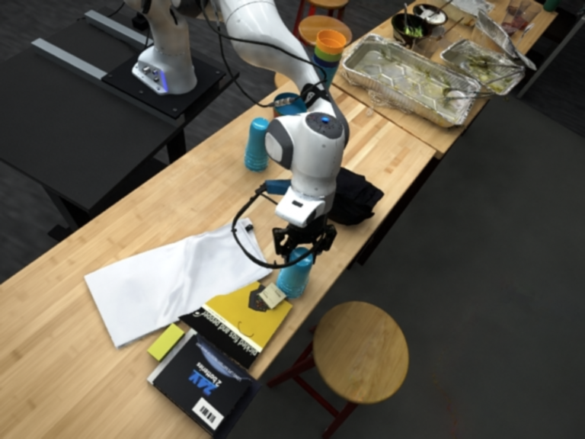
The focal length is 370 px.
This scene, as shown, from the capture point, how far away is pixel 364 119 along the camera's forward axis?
4.479ft

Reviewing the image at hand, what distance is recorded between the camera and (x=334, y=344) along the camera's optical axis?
4.006 feet

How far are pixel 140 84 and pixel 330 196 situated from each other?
93.2 centimetres

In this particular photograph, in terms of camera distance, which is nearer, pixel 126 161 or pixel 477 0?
pixel 126 161

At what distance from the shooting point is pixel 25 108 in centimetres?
121.6

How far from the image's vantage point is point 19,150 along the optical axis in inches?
44.40

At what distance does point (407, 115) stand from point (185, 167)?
852mm

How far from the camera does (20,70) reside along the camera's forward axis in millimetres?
1301

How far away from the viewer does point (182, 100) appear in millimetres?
1276

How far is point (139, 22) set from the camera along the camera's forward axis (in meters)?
1.488

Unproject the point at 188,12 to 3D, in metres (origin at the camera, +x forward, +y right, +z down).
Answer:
(0.788, -0.221, -0.439)

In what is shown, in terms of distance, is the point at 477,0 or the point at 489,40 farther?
the point at 477,0

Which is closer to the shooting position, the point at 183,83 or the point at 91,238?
the point at 91,238

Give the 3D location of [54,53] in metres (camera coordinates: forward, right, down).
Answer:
(1.316, -0.843, -0.587)

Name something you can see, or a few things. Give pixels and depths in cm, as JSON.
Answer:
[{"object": "white folded cloth", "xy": [181, 273], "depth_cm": 90.9}, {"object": "cling film", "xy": [373, 95], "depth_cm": 142.0}, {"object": "foil tray", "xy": [492, 31], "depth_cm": 166.1}, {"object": "black box", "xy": [212, 384], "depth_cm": 77.1}]

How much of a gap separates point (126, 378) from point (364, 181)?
0.775 meters

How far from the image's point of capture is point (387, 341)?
125.3 centimetres

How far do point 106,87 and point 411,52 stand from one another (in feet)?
3.930
